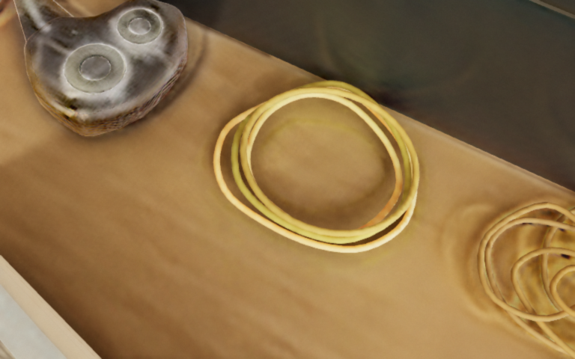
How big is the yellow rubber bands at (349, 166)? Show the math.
Real span ≈ 5.5 cm
Edges: (241, 136), (417, 186)
Span in the image = √((417 − 241)² + (186 − 136)²) = 183 px
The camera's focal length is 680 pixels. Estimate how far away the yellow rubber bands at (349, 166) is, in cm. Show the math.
Distance = focal length × real span ÷ span in the image = 680 × 5.5 ÷ 183 = 20.4 cm
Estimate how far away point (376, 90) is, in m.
0.222
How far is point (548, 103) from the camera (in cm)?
19.0
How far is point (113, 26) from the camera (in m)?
0.222
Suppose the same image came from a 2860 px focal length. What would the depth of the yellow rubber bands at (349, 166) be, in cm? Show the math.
Distance = focal length × real span ÷ span in the image = 2860 × 5.5 ÷ 183 = 86.0 cm
